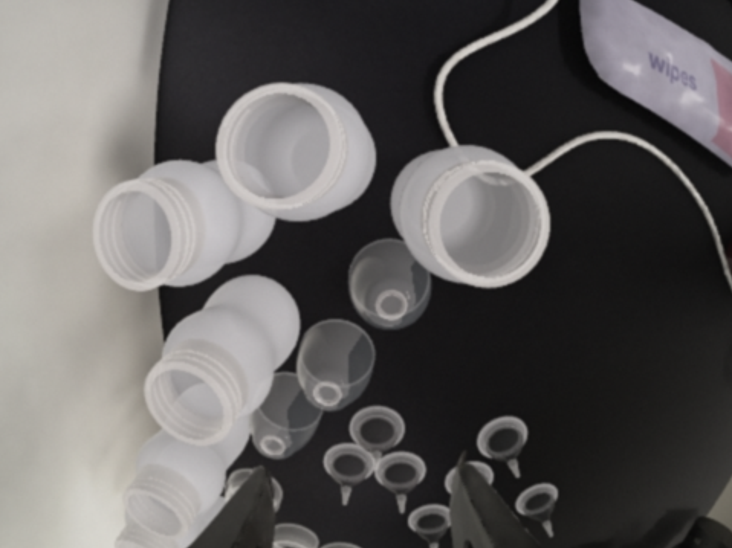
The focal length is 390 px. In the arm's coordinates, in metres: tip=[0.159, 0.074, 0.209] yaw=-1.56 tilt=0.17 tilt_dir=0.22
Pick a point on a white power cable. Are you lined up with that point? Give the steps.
White power cable: at (488, 38)
Spot straight below the gripper: (372, 324)
Error right in the picture ≈ 0.055 m
Error up in the picture ≈ 0.147 m
Picture right, in the arm's axes = (cos(yaw), sin(yaw)) = (cos(-1.56), sin(-1.56)) = (0.011, -1.000)
Picture up, in the arm's axes = (-sin(yaw), cos(yaw)) = (1.000, 0.011)
Move = error right · picture right + error up · picture up = 0.055 · (0.011, -1.000) + 0.147 · (1.000, 0.011) = (0.148, -0.053) m
New position = tip + move = (0.159, 0.074) + (0.148, -0.053) = (0.307, 0.021) m
Distance to move = √(0.148² + (-0.053)²) = 0.157 m
Lined up (within 0.02 m)? 0.157 ≥ 0.02, so no
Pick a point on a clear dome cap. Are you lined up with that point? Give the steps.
Clear dome cap: at (396, 303)
Spot straight below the gripper: (372, 324)
Error right in the picture ≈ 0.010 m
Error up in the picture ≈ 0.020 m
Picture right, in the arm's axes = (cos(yaw), sin(yaw)) = (cos(-1.56), sin(-1.56)) = (0.011, -1.000)
Picture up, in the arm's axes = (-sin(yaw), cos(yaw)) = (1.000, 0.011)
Move = error right · picture right + error up · picture up = 0.010 · (0.011, -1.000) + 0.020 · (1.000, 0.011) = (0.020, -0.010) m
New position = tip + move = (0.159, 0.074) + (0.020, -0.010) = (0.179, 0.064) m
Distance to move = √(0.020² + (-0.010)²) = 0.022 m
Lined up (within 0.02 m)? 0.022 ≥ 0.02, so no
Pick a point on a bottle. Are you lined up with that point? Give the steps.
Bottle: at (208, 357)
Spot straight below the gripper: (372, 324)
Error right in the picture ≈ -0.058 m
Error up in the picture ≈ 0.013 m (measured in the arm's xy plane; from this camera angle, the point appears below the landing spot)
Picture right, in the arm's axes = (cos(yaw), sin(yaw)) = (cos(-1.56), sin(-1.56)) = (0.011, -1.000)
Picture up, in the arm's axes = (-sin(yaw), cos(yaw)) = (1.000, 0.011)
Move = error right · picture right + error up · picture up = -0.058 · (0.011, -1.000) + 0.013 · (1.000, 0.011) = (0.012, 0.058) m
New position = tip + move = (0.159, 0.074) + (0.012, 0.058) = (0.171, 0.132) m
Distance to move = √(0.012² + 0.058²) = 0.059 m
Lined up (within 0.02 m)? 0.059 ≥ 0.02, so no
